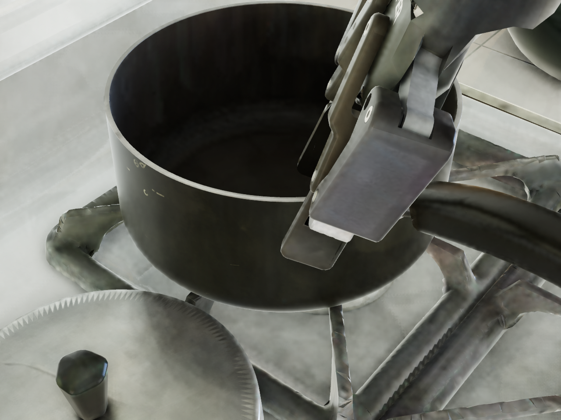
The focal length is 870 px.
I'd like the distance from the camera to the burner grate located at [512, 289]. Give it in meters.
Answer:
The range from the camera to the burner grate located at [512, 289] is 0.469m.
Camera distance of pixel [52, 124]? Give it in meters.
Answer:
The picture puts pixel [52, 124] at a depth of 0.553m.
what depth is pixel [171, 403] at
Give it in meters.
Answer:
In this image, the depth of pixel [171, 403] is roughly 0.400m.
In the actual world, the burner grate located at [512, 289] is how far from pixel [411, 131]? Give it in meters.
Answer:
From the burner grate located at [512, 289] to pixel [411, 131] it is 0.234m.
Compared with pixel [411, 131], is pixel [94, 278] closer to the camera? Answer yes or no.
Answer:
No
